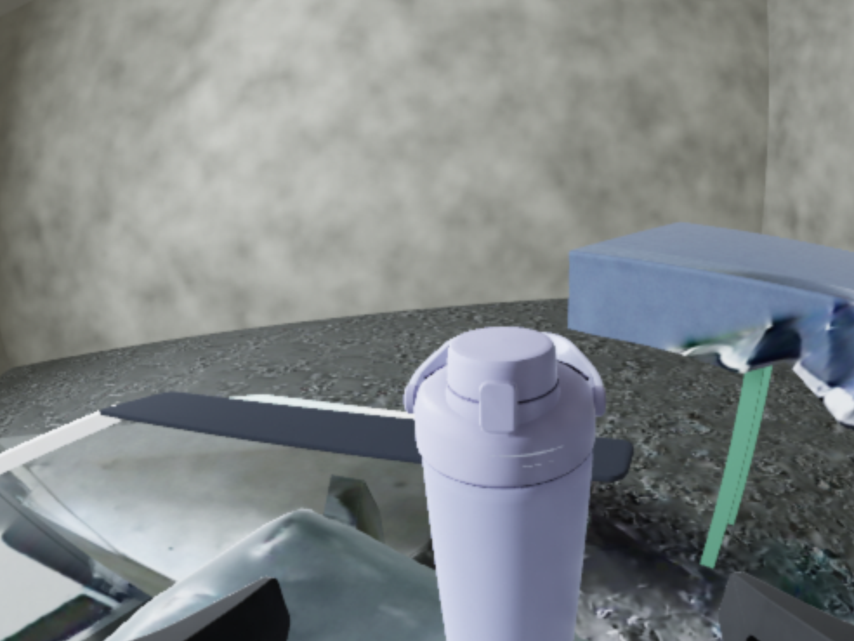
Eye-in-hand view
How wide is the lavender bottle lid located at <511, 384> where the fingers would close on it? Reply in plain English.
75 millimeters or so.

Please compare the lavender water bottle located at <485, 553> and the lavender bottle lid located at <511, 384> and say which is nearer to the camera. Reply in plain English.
The lavender bottle lid, by the look of it.

